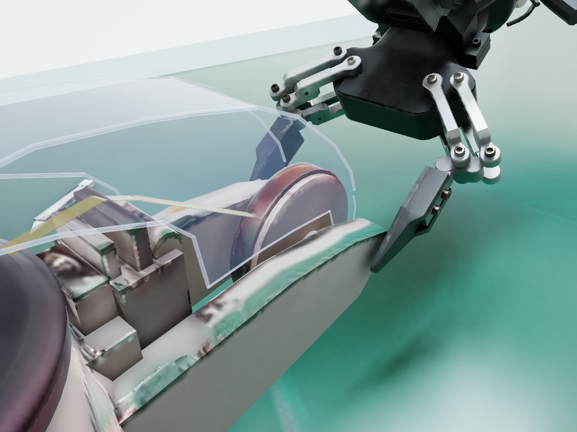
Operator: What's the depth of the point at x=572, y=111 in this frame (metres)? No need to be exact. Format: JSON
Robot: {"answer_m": 0.61}
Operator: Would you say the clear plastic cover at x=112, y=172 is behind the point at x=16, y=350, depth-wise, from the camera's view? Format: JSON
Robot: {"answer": true}
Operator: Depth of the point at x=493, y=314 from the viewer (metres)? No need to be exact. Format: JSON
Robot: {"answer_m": 0.31}
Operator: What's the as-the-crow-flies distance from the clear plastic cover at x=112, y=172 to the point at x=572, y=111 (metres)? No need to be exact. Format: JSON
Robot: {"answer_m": 0.65}
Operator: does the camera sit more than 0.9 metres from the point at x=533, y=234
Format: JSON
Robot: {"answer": false}
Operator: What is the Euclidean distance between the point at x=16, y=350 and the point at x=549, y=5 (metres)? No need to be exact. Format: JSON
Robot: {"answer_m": 0.30}
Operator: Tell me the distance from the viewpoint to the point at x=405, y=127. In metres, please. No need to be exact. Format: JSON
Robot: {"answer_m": 0.27}
